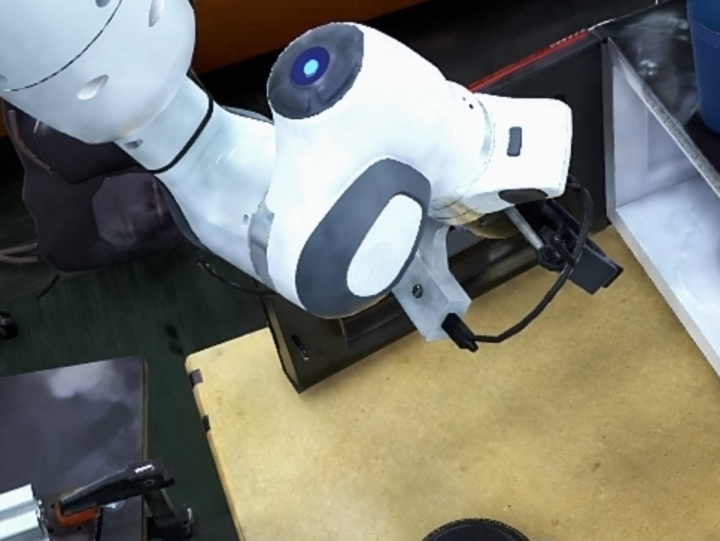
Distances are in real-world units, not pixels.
Going straight from the spot at pixel column 91, row 191 to the spot at pixel column 684, row 295 covers 4.5 ft.
The spot at pixel column 216, row 480 appears at a camera distance of 7.2 ft.
Going straight from the spot at pixel column 410, row 43 to the spot at pixel column 306, row 359 covers 5.3 ft.
Between the spot at pixel column 580, row 194 and the spot at pixel column 410, row 43, the one closer to the camera is the spot at pixel column 580, row 194.
Looking through the camera, the spot at pixel column 91, row 191 is about 8.0 ft away.
Given the spot at pixel column 462, row 57 and the spot at pixel column 684, row 295, the farther one from the lens is the spot at pixel column 462, row 57.
The spot at pixel column 306, row 359 sits 4.4 ft from the camera.
